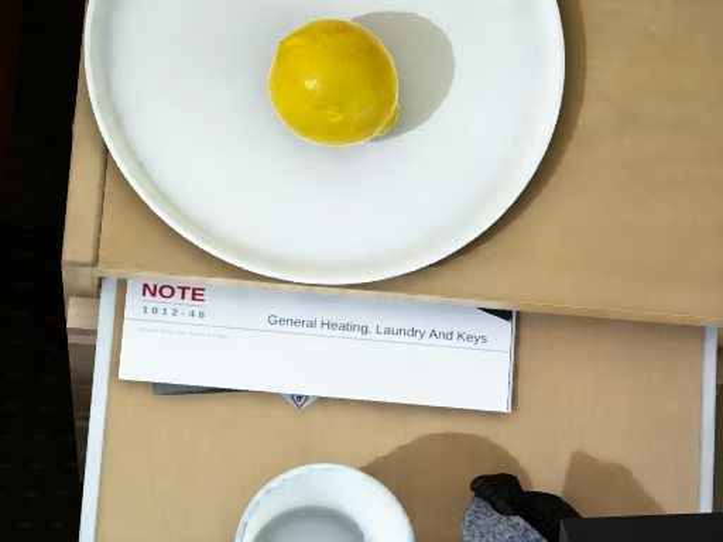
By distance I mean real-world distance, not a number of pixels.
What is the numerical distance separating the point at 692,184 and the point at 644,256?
51 millimetres

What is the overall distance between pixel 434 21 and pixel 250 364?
21.7 centimetres

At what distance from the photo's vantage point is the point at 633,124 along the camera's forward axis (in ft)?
4.532

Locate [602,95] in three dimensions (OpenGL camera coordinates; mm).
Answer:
(135, 98, -1384)

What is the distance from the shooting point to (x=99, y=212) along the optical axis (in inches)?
52.67

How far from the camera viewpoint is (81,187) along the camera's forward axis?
1340mm

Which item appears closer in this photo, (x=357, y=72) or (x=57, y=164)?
(x=357, y=72)

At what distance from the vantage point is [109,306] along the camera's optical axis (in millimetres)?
1365

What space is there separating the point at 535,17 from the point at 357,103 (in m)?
0.139

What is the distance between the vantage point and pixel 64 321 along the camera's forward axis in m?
2.069

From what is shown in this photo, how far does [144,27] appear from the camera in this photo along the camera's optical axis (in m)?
1.358

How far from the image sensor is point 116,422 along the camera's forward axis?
53.15 inches

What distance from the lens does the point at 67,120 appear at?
6.937 feet

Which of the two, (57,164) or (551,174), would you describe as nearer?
(551,174)

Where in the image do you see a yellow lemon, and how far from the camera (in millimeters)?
[352, 71], 1295 millimeters

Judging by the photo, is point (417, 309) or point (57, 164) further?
point (57, 164)

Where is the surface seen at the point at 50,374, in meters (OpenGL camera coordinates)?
(-0.259, -0.086, -2.057)

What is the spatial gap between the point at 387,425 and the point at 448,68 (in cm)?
20.1
